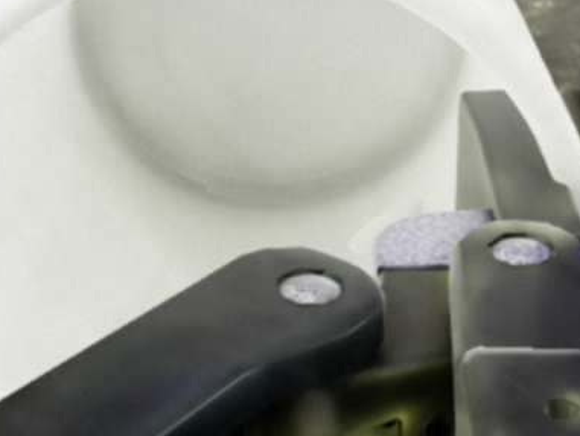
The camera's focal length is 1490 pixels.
distance from camera to the spot at pixel (22, 3): 14 cm
distance the spot at pixel (487, 404) to the spot at pixel (22, 3): 6 cm
estimated depth of the spot at pixel (560, 351): 10 cm
the spot at pixel (347, 383)–the spot at pixel (107, 395) distance: 2 cm
the spot at pixel (107, 395) observed depth: 11 cm
camera depth of the spot at pixel (156, 223): 22 cm
